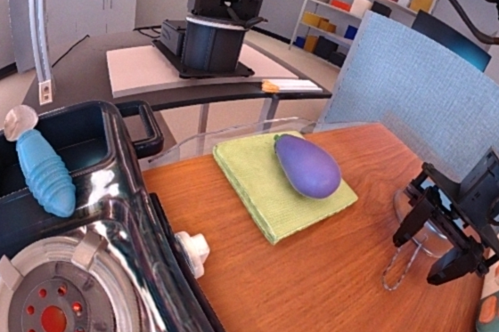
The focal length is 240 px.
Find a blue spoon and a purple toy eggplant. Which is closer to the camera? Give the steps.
Blue spoon: at (55, 193), depth ≈ 8.3 cm
Purple toy eggplant: at (307, 173), depth ≈ 16.4 cm
Compare the depths: 8.3 < 16.4
Closer: blue spoon
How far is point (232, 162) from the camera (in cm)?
19.7
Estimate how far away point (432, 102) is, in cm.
36.4
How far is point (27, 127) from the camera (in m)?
0.11
